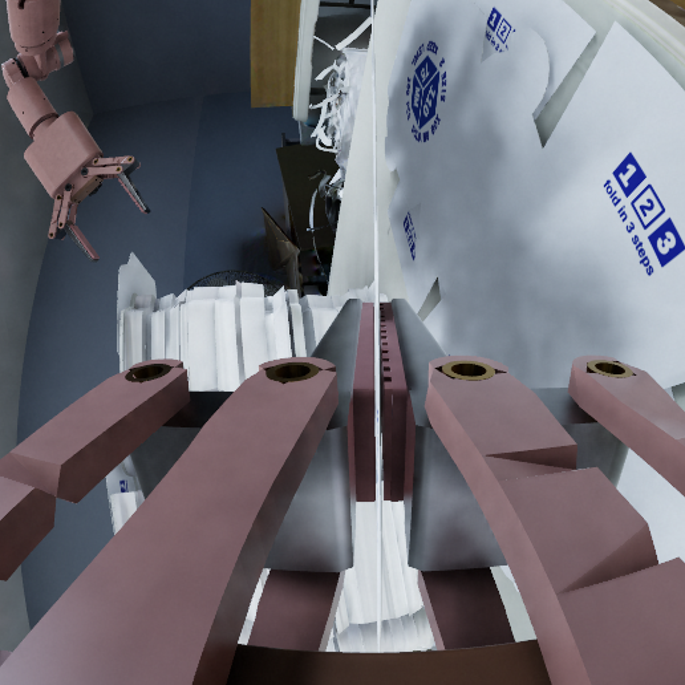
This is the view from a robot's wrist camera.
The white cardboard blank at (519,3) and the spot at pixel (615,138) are 9.7 cm apart.
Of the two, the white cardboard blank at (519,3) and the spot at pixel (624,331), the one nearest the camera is the spot at pixel (624,331).
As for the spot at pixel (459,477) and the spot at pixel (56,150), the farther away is the spot at pixel (56,150).
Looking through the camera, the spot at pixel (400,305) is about 9.9 cm away.
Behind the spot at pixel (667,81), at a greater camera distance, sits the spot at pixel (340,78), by 93.1 cm.
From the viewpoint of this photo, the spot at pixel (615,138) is 10.9 cm away.
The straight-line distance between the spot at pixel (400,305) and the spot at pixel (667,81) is 10.9 cm.
